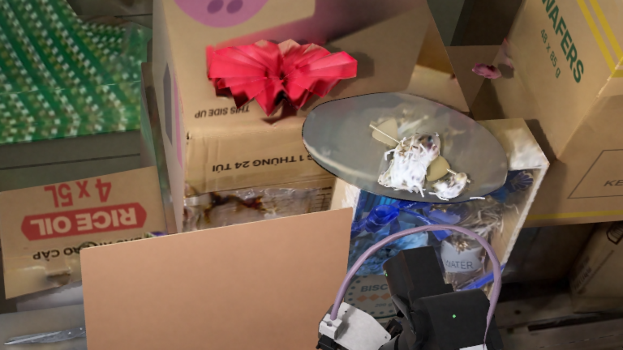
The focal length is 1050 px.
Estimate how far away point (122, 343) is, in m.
1.245
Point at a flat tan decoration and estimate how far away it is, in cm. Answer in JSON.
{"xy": [439, 172], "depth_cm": 133.0}
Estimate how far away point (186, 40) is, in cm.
146.3
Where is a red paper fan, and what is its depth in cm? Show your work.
Position in the image: (255, 73)
Opposite edges: (218, 87), (355, 59)
Size in the image = √((355 - 218)² + (87 - 59)²) = 140 px
Physical size ≈ 18.8 cm
Depth = focal length × physical size / size in the image = 1050 × 18.8 / 140 = 141.0 cm
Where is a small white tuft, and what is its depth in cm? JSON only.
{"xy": [459, 181], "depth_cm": 131.9}
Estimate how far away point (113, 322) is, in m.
1.224
